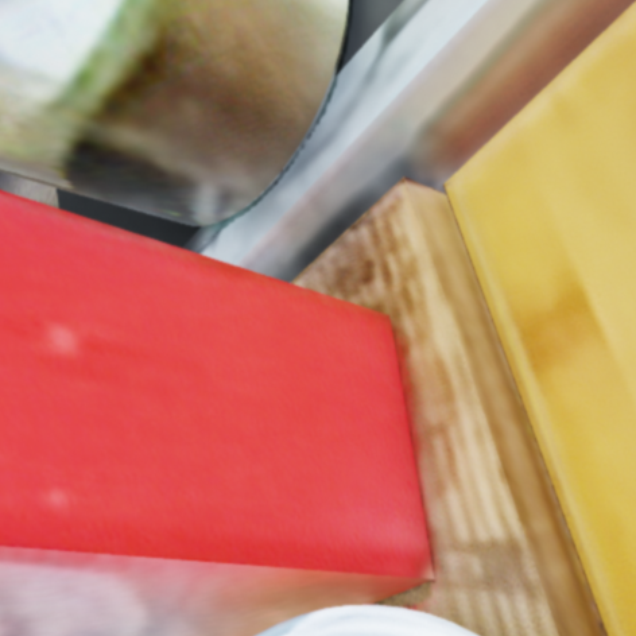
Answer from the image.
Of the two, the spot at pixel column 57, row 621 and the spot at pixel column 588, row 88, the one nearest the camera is the spot at pixel column 57, row 621.
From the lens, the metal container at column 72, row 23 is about 244 mm away.
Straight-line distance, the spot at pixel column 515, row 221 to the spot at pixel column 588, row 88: 37 mm.
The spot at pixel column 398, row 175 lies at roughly 290 mm from the camera.
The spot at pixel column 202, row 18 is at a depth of 260 mm.
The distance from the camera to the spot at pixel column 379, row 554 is 220 mm.
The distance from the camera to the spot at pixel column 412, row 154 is 284 mm.
